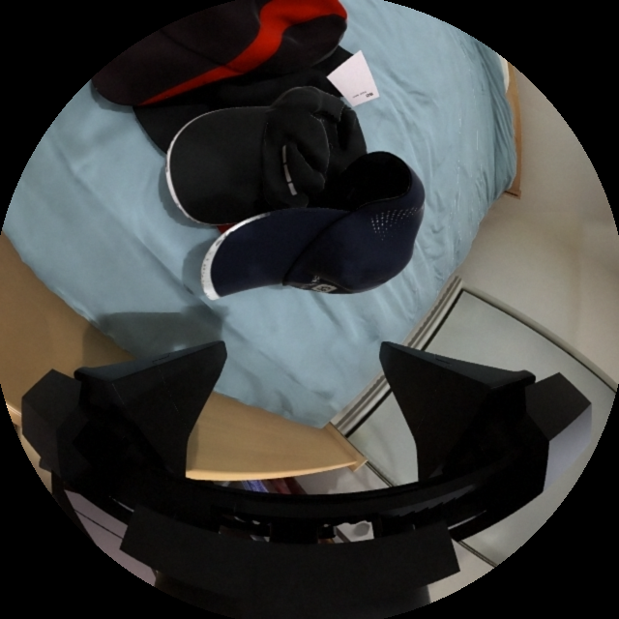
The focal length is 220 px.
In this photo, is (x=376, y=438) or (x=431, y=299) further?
(x=376, y=438)

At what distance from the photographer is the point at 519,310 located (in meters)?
0.913

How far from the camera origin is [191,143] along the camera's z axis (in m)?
0.123

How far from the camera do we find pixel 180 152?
122mm

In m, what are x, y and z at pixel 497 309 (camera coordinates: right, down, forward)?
(1.225, 0.003, 1.059)

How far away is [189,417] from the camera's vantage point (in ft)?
0.247

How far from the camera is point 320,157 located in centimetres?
15.1

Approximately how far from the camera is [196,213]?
170 millimetres

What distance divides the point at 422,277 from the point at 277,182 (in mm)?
613

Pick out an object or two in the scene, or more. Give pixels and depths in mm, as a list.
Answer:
- navy cap (317, 250): 156 mm

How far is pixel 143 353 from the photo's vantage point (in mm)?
183

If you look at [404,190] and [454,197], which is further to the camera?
[454,197]

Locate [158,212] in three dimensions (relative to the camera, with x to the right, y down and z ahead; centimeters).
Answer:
(-15.2, -9.8, 16.9)

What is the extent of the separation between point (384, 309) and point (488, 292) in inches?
44.40

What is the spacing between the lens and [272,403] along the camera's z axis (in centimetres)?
42.2

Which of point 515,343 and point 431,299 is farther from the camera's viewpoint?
point 515,343

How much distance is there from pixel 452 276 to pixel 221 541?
1.628 meters

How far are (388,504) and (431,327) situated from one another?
1.327 metres
